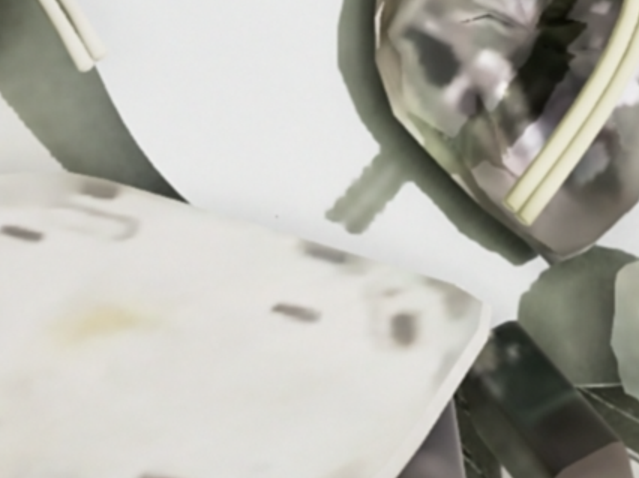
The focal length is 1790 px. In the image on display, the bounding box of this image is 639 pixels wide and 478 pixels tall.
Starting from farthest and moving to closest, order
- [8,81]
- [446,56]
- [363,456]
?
[8,81] → [446,56] → [363,456]

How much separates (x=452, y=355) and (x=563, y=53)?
57mm

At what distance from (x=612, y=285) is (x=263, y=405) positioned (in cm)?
7.1

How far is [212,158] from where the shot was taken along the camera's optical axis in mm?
313

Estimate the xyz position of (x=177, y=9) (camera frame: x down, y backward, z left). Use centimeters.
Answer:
(-4.0, -31.3, 2.5)

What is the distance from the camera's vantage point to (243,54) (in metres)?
0.314

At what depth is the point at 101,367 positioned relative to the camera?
283 mm

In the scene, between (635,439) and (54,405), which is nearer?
(54,405)

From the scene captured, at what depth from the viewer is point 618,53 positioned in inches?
11.07

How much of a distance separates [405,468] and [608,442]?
0.031 m

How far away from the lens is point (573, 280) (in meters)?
0.309

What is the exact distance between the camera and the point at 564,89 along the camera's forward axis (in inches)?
11.72

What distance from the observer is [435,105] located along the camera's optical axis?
0.301 metres

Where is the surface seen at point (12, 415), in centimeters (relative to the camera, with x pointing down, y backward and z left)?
(2.7, -27.7, 4.7)

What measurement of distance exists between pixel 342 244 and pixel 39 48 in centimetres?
8.0

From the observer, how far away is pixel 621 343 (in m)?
0.290

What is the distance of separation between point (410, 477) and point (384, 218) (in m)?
0.058

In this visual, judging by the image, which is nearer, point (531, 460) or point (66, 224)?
point (531, 460)

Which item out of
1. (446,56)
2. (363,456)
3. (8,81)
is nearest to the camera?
(363,456)

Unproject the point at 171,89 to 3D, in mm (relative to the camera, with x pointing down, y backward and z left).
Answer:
(-26, -313, 26)

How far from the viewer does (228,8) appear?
0.314 metres

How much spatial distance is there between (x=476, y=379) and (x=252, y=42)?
72 mm

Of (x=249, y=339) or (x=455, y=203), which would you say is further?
(x=455, y=203)
